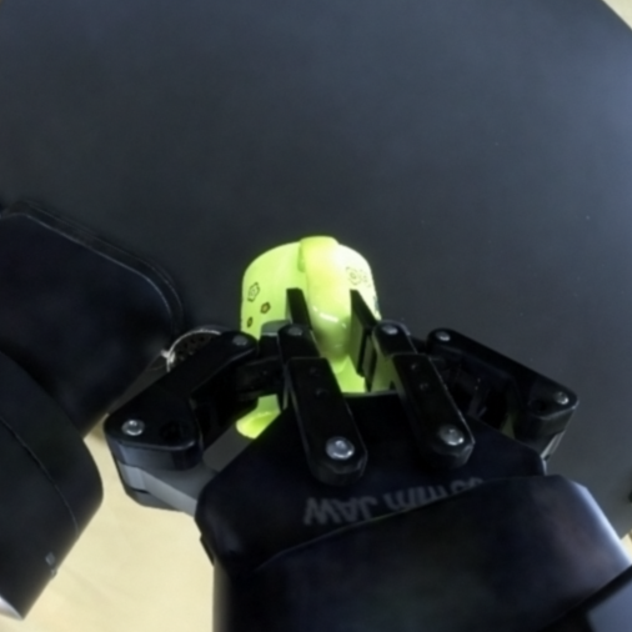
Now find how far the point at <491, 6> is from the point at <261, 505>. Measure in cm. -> 37.3cm.
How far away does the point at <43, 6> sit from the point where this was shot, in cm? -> 22.8cm.
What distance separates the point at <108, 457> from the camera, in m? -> 0.465m.
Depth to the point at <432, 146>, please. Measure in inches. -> 11.0in.
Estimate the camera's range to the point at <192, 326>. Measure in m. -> 0.360m.
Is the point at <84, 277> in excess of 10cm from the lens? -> Yes.
